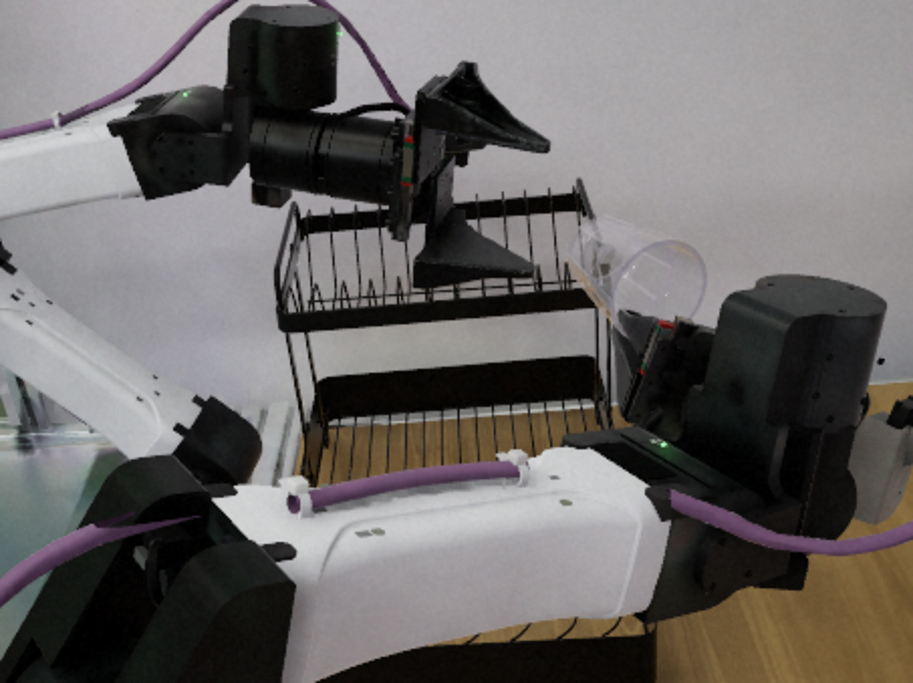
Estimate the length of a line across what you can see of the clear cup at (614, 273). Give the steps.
Actual size ≈ 8.8 cm
Edges: (566, 254), (698, 307)
Size in pixels = sqrt((698 - 566)^2 + (307 - 254)^2) = 142 px
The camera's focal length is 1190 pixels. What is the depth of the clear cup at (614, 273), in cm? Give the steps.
Distance = focal length * actual size / size in pixels = 1190 * 8.8 / 142 = 73.7 cm
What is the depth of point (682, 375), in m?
0.62
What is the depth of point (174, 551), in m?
0.39
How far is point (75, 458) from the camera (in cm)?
126.9
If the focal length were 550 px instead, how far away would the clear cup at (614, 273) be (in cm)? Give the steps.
Distance = focal length * actual size / size in pixels = 550 * 8.8 / 142 = 34.1 cm
